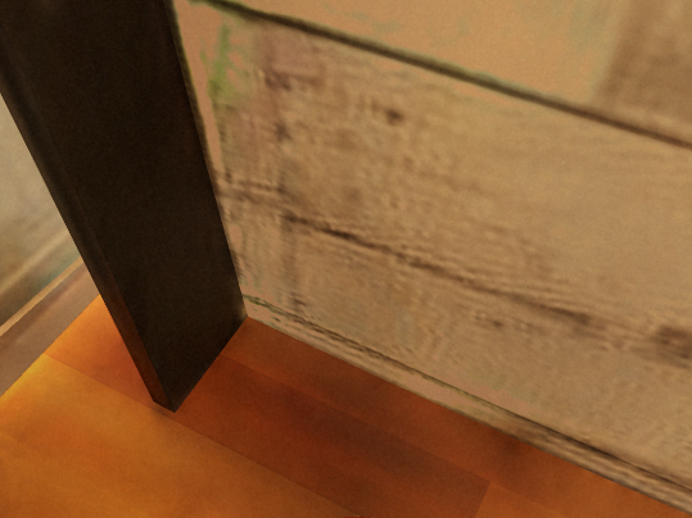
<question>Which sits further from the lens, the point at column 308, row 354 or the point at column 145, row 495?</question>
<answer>The point at column 308, row 354.</answer>
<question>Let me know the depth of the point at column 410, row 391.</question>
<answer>Roughly 20.5 cm.</answer>
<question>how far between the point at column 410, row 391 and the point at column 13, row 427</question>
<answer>Roughly 13.6 cm.</answer>
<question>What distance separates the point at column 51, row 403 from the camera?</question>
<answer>Roughly 20.6 cm.</answer>
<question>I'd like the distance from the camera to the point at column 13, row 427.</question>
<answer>Roughly 20.0 cm.</answer>
